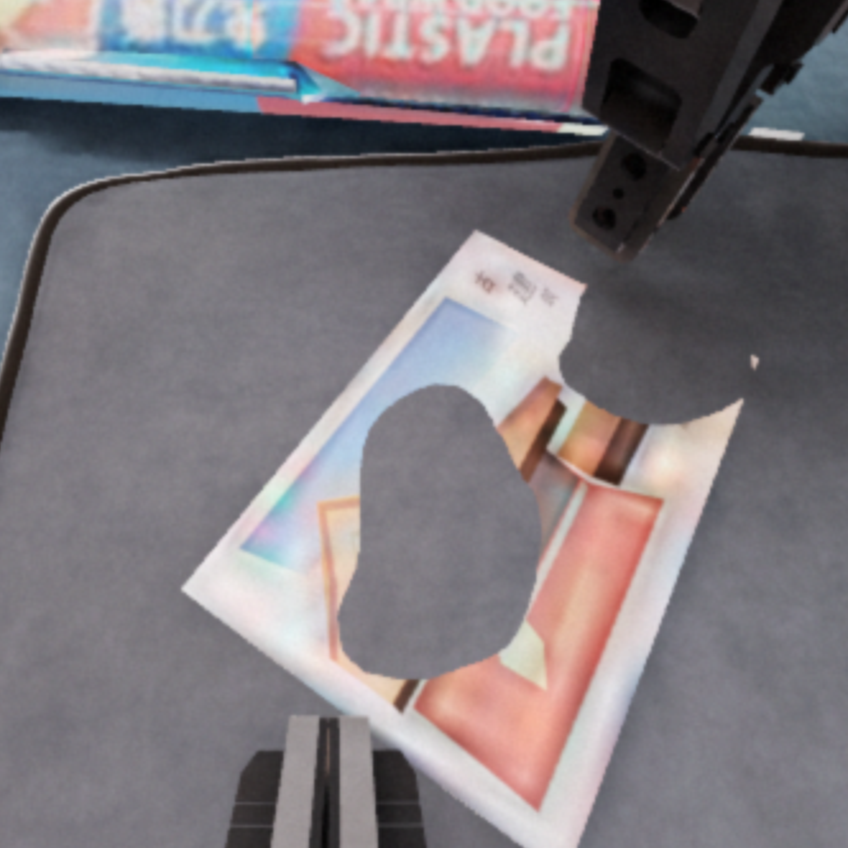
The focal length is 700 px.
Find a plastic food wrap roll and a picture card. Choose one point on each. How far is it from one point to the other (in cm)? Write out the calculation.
Plastic food wrap roll: at (210, 19), depth ≈ 22.1 cm
Picture card: at (609, 598), depth ≈ 16.0 cm
Difference across the image ≈ 19.8 cm
Depth difference = 22.1 - 16.0 = 6.1 cm
Total distance = √(difference across the image² + depth difference²) = √(19.8² + 6.1²) = 20.7 cm
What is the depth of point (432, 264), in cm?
21.3
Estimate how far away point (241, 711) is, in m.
0.149
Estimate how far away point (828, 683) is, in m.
0.151
